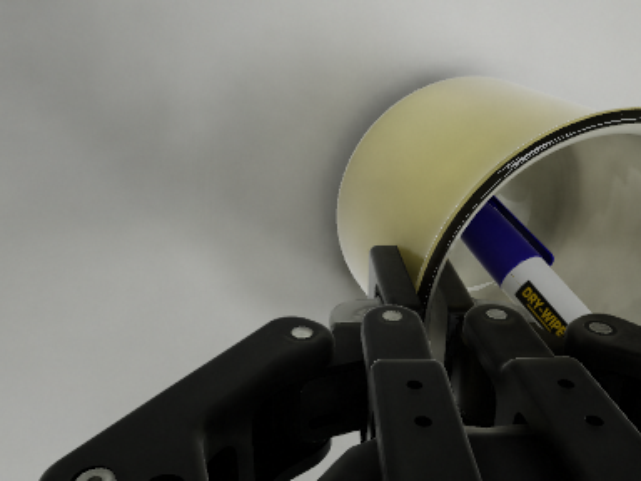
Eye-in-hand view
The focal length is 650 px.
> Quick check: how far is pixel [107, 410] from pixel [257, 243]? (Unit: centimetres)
8.0
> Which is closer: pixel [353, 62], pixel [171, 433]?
pixel [171, 433]
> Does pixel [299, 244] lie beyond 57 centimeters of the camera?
no
